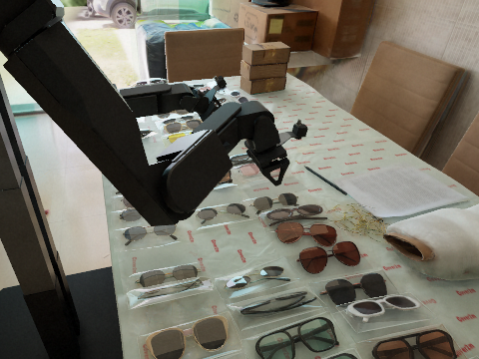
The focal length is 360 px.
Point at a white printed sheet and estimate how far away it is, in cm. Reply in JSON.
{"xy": [414, 185], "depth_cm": 102.0}
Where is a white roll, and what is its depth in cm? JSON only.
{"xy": [426, 240], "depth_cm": 73.2}
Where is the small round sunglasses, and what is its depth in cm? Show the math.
Pixel: (265, 202)
Opposite edges: (248, 208), (304, 198)
Size in pixels = sqrt((304 - 248)^2 + (208 - 198)^2) = 57 px
Actual size: about 15.8 cm
Distance = focal length * actual size / size in pixels = 360 * 15.8 / 57 = 99.8 cm
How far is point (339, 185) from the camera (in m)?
1.022
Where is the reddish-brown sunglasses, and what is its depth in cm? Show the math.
Pixel: (349, 256)
Opposite edges: (300, 263), (359, 251)
Size in pixels = sqrt((359 - 300)^2 + (263 - 251)^2) = 60 px
Actual size: about 13.8 cm
Distance = focal length * actual size / size in pixels = 360 * 13.8 / 60 = 82.8 cm
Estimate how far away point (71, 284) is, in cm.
137.5
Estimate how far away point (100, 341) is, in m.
1.181
